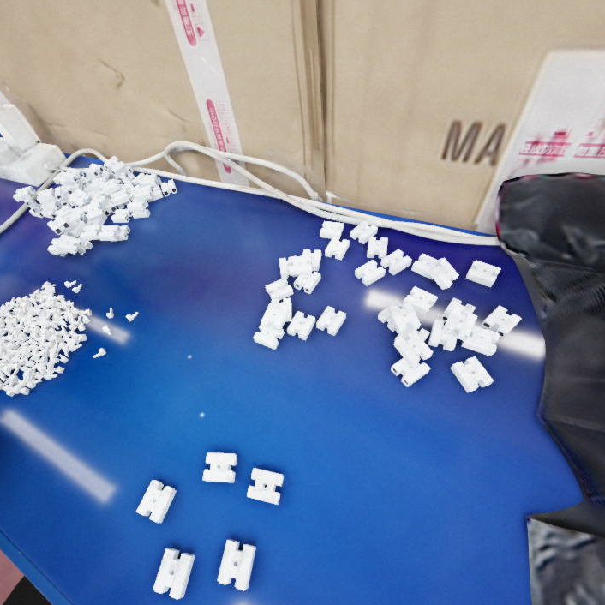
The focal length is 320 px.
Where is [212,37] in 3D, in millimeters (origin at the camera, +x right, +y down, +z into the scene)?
(-87, -243, 302)

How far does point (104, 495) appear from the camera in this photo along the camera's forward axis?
20.4cm

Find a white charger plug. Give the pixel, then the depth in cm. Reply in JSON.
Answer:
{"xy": [15, 121], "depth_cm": 44.3}

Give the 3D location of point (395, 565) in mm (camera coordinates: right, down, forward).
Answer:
(51, 150, 178)

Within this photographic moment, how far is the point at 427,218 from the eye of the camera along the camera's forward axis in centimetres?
33.9

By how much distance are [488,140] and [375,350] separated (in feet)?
0.595

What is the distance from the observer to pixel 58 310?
302 mm

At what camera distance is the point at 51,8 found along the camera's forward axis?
1.112 ft

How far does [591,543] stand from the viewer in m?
0.168

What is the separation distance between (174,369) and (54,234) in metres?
0.286

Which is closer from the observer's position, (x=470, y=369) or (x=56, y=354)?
(x=470, y=369)

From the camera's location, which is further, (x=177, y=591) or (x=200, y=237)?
(x=200, y=237)

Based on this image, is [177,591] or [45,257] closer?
[177,591]

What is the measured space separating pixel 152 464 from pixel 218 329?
118 mm

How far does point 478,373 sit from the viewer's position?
0.235m

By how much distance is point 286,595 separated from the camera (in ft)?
0.562

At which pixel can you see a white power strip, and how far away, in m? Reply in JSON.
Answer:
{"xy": [37, 168], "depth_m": 0.450}

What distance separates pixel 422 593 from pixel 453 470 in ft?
0.224

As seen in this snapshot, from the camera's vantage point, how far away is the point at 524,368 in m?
0.243

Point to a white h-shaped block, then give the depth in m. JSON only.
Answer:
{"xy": [224, 470], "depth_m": 0.204}
